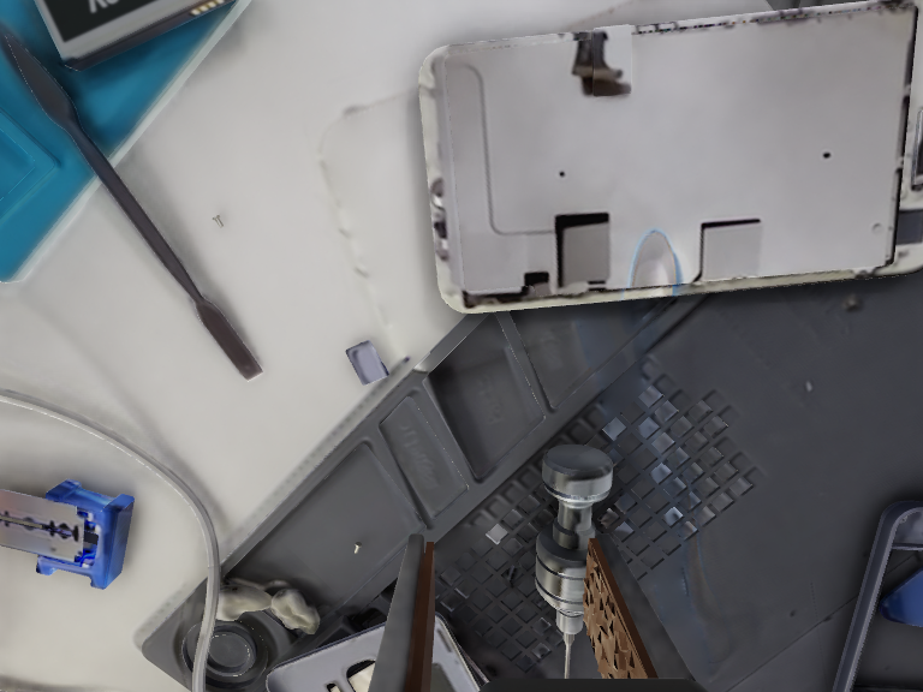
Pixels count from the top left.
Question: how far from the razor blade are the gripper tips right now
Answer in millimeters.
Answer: Around 172 mm, I'd say.

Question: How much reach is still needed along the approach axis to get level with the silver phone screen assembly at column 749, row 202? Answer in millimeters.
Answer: Something like 37 mm.

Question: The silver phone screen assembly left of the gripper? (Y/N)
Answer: N.

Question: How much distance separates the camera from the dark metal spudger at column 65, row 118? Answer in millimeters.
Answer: 151 mm, roughly.

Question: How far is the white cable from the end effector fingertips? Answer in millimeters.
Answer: 114 mm from the fingertips.

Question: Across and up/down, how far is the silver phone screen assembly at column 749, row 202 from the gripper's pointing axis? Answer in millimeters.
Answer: It's 74 mm to the right and 101 mm up.

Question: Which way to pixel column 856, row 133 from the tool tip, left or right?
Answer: Right, no doubt.

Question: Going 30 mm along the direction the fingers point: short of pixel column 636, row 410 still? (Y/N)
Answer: Y.

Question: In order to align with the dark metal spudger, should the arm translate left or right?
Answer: The answer is left.

